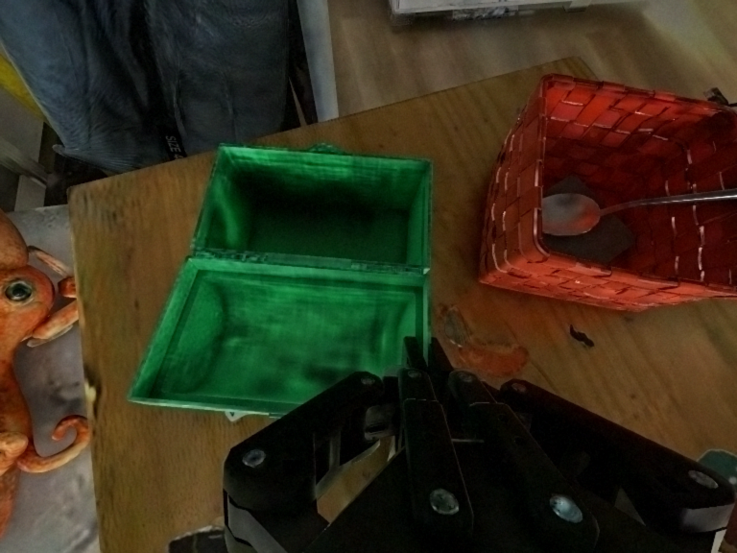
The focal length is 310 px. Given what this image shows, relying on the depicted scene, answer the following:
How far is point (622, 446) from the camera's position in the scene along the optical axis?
0.088 metres

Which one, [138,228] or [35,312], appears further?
[35,312]

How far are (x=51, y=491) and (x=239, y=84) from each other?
0.842 metres

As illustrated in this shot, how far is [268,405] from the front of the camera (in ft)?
0.496

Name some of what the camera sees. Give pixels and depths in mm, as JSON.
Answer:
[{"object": "metal spoon", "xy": [583, 212], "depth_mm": 229}]

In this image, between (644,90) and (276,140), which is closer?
(644,90)

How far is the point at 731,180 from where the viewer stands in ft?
0.626

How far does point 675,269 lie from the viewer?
0.207 meters

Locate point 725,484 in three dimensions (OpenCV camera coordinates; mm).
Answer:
(88, 51, 78)

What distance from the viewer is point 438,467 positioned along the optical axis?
0.238 ft

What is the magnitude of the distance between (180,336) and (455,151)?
0.256 meters

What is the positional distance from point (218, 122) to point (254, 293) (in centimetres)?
32.5

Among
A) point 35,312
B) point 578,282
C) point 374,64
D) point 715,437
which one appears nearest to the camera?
point 578,282

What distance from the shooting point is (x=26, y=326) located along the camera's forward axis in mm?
621

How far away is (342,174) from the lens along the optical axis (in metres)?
0.217

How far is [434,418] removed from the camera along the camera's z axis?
3.52 inches

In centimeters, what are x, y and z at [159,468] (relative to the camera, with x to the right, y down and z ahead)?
(-13.0, 12.0, 19.6)

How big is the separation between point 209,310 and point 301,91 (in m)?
0.483
